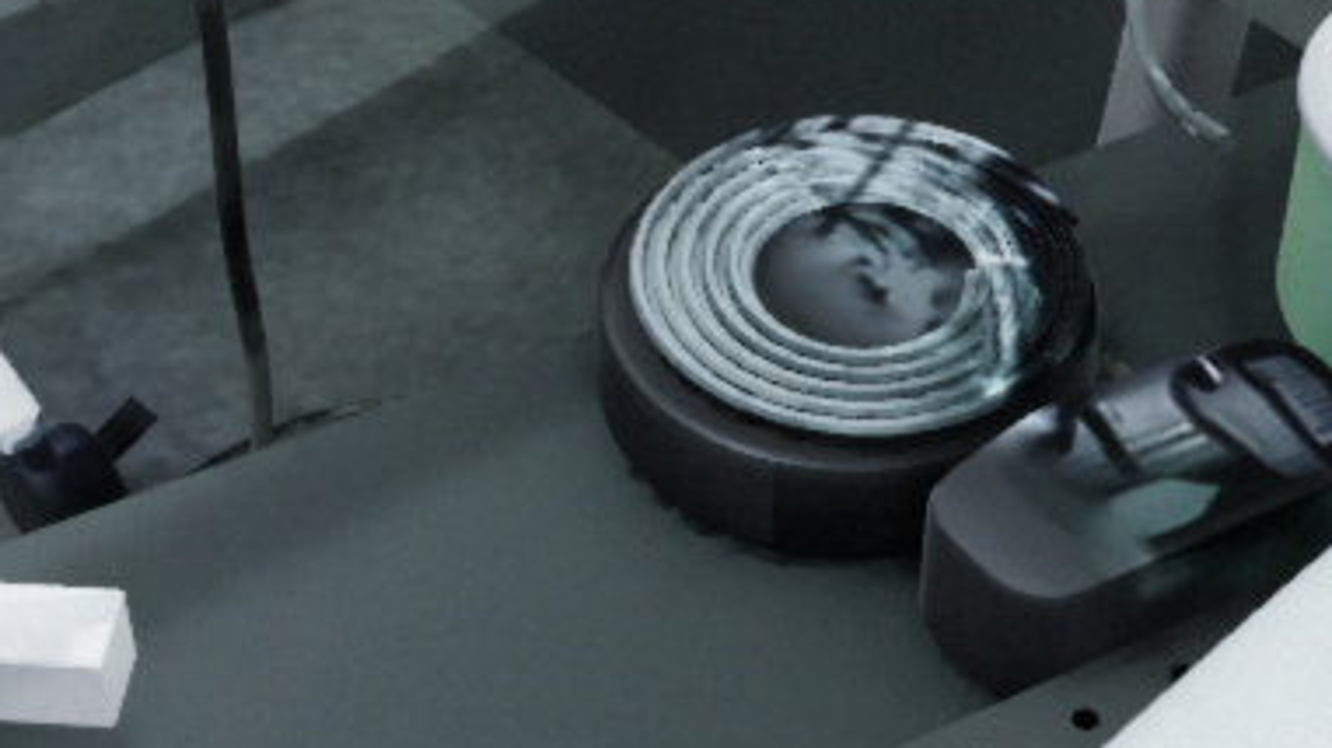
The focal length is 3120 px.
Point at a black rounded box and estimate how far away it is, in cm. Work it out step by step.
Pixel: (1005, 588)
Endpoints: (1092, 385), (1193, 614)
Size in the image = √((1193 - 1092)² + (614 - 385)²) = 250 px
Real size ≈ 5.7 cm
Distance from the camera = focal length × real size / size in the image = 3120 × 5.7 / 250 = 71.1 cm
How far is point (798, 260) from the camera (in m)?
0.74
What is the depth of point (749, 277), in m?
0.73
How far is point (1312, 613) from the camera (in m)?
0.50
